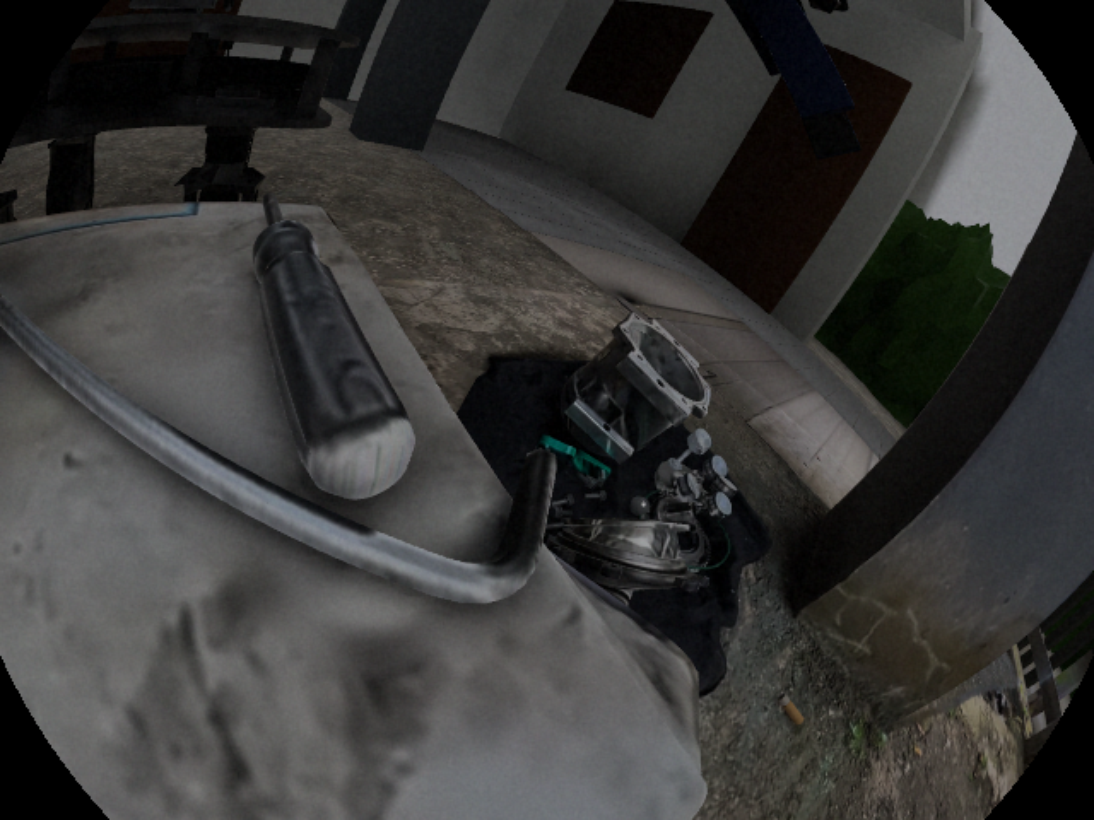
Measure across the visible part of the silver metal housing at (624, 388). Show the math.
Real size ≈ 12.3 cm
Edge pixels: (593, 357), (664, 428)
Size in pixels = √((664 − 593)² + (428 − 357)²) = 100 px
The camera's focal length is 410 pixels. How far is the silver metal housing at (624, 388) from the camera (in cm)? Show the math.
Distance = focal length × real size / size in pixels = 410 × 12.3 / 100 = 50.4 cm
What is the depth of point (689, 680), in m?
0.102
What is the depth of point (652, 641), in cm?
11.2
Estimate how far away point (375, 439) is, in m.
0.070
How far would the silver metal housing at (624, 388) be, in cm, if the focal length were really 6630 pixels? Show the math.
Distance = focal length × real size / size in pixels = 6630 × 12.3 / 100 = 815.5 cm
